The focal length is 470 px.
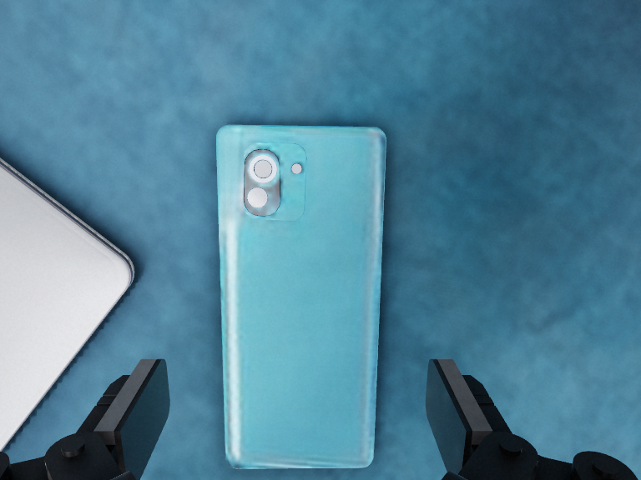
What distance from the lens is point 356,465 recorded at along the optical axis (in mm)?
228

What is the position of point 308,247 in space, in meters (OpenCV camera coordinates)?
(-0.006, 0.004, 0.212)

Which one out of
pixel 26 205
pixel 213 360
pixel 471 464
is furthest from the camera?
pixel 213 360

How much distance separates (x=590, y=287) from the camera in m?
0.225

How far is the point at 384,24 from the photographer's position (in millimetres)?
206

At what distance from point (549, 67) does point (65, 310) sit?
24.2 cm

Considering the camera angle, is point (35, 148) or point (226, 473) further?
point (226, 473)

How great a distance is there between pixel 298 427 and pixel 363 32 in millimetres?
185

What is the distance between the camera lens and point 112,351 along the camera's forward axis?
22.6 cm

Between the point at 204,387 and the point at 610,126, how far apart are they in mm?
226

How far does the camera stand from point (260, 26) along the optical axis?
20.5 cm

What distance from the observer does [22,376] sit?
211mm

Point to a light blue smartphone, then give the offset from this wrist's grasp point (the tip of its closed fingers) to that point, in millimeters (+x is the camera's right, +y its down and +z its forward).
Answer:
(297, 180), offset (-2, -72, 47)

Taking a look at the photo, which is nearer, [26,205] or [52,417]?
[26,205]

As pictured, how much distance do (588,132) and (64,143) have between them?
23.9 centimetres

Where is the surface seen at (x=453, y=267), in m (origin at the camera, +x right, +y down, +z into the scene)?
(0.063, 0.013, 0.223)

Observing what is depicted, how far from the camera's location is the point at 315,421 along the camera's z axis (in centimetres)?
22.4

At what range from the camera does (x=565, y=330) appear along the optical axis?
0.748 ft
